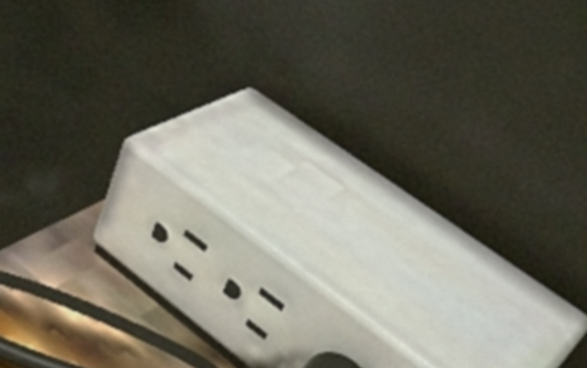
Q1. Are the camera and the white power outlet box at pixel x=332, y=332 more than 6.1 inches apart? Write 1 for yes and 0 for no.
A1. 1

Q2. camera to point x=350, y=338 distance pls
A2. 11.3 inches.

Q3. Work out how far the white power outlet box at pixel x=332, y=332 is from point x=384, y=110.
A3. 3.7 inches.

Q4. Point x=384, y=110 is how far from the camera?
A4. 13.9 inches.

Q5. Point x=502, y=224 is how far from the camera?
A5. 13.6 inches.

Q6. Say how far point x=525, y=240 is from point x=502, y=224.
A6. 0.3 inches.

